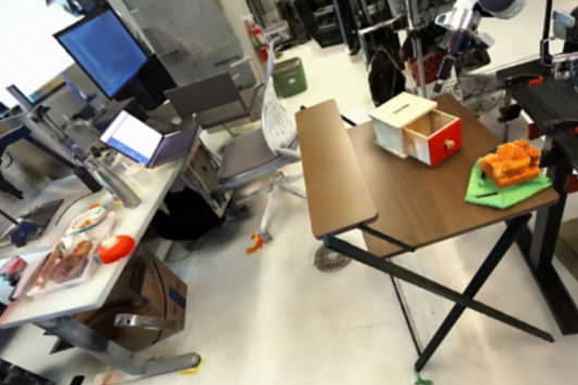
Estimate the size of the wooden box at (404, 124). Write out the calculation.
Physical span ≈ 29.2 cm
Edges: (368, 113), (462, 143)
Span in the image = √((462 − 368)² + (143 − 113)²) = 99 px
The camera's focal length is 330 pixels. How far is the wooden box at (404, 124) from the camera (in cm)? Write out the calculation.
Depth = focal length × physical span / span in the image = 330 × 29.2 / 99 = 97.3 cm
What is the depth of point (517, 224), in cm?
78.3
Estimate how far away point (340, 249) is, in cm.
68.2
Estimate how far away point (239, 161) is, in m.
1.789
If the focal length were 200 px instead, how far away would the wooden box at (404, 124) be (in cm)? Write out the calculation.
Depth = focal length × physical span / span in the image = 200 × 29.2 / 99 = 59.0 cm
